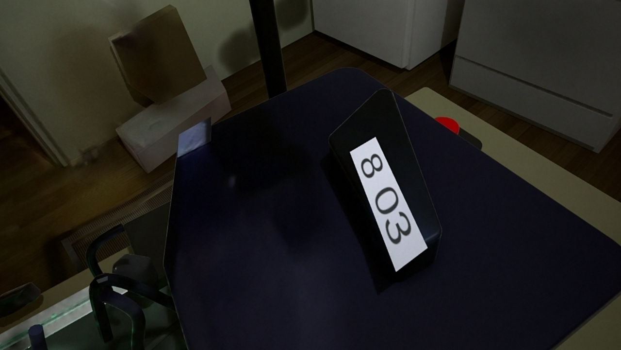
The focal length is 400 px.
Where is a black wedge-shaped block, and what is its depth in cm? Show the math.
Position in the image: (375, 145)
Opposite edges: (348, 200), (422, 173)
Size in the image = √((422 − 348)² + (200 − 173)²) = 79 px
True size ≈ 7.3 cm
Distance = focal length × true size ÷ size in the image = 400 × 7.3 ÷ 79 = 37.0 cm
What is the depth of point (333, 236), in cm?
37.2
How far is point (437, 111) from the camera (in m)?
0.713
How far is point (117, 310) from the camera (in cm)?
47.0
